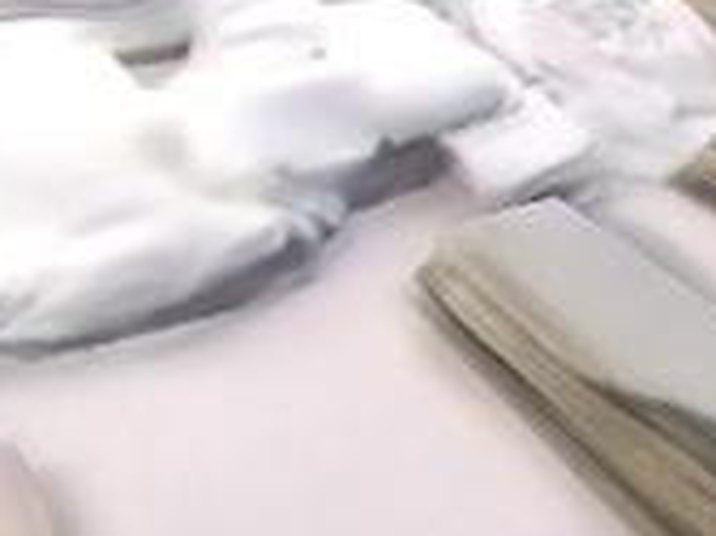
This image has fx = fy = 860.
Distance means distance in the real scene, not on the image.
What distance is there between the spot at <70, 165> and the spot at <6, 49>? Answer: 5.0 inches
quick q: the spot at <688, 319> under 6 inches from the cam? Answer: No
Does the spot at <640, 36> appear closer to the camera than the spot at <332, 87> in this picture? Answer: No
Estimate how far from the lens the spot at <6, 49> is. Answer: 20.7 inches
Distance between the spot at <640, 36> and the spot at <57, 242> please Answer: 17.6 inches
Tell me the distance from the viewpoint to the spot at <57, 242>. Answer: 16.3 inches
